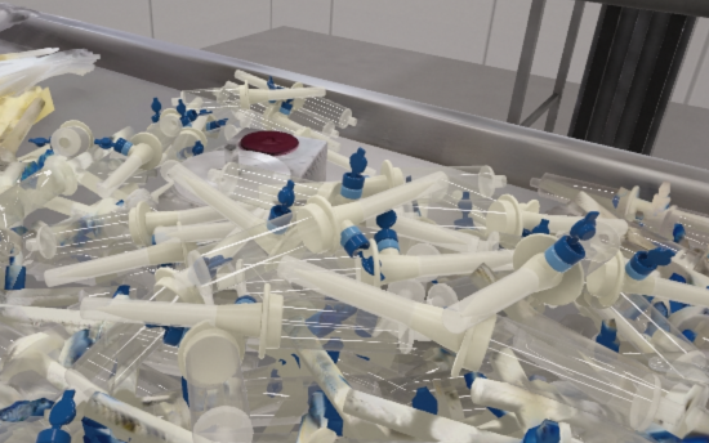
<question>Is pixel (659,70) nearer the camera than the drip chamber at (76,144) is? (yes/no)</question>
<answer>no</answer>
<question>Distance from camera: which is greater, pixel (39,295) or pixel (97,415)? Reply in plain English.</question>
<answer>It's pixel (39,295).</answer>
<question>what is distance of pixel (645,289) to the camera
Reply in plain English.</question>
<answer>8 in from the camera.</answer>
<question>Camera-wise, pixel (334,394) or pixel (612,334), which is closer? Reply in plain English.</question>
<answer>Pixel (334,394) sits closer.</answer>
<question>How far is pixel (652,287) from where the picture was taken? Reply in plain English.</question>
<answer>The depth is 8 in.</answer>
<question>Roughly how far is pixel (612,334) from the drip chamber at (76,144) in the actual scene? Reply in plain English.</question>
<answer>The distance is about 9 in.</answer>
